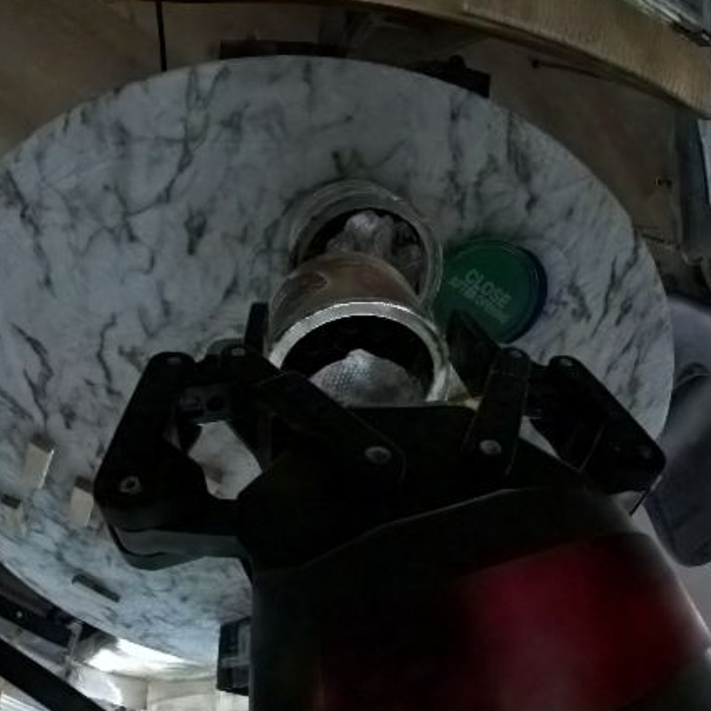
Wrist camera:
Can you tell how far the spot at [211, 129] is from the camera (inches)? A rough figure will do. 9 inches
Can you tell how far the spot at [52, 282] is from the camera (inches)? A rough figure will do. 10 inches
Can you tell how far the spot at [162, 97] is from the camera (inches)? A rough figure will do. 8 inches
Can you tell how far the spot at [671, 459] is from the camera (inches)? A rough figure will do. 41 inches
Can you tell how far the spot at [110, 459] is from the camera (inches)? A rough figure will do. 3 inches
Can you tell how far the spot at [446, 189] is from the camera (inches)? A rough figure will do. 10 inches
